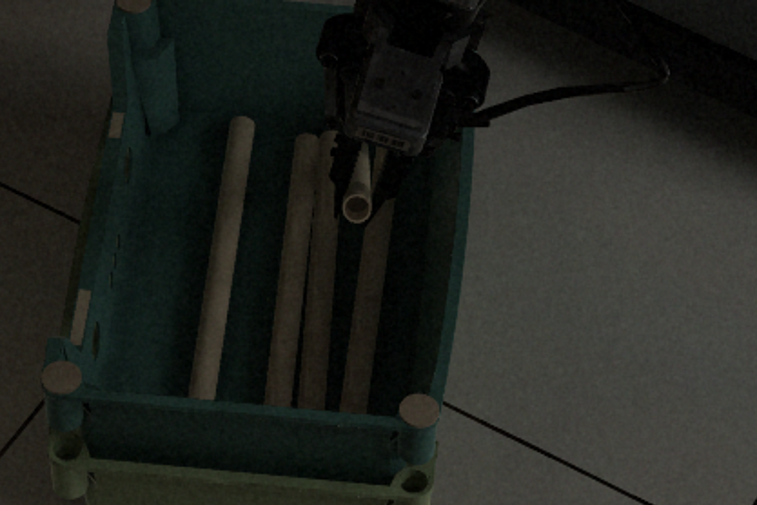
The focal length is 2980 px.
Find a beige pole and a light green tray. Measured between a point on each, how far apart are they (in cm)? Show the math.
Beige pole: at (287, 311), depth ≈ 176.8 cm
Light green tray: at (236, 495), depth ≈ 170.9 cm
Offset in the image plane ≈ 11.0 cm
Depth offset = 176.8 - 170.9 = 5.9 cm
Total distance = sqrt(offset in the image plane^2 + depth offset^2) = sqrt(11.0^2 + 5.9^2) = 12.5 cm
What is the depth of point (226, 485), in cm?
170.0
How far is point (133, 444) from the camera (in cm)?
168.5
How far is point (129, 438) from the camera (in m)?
1.680
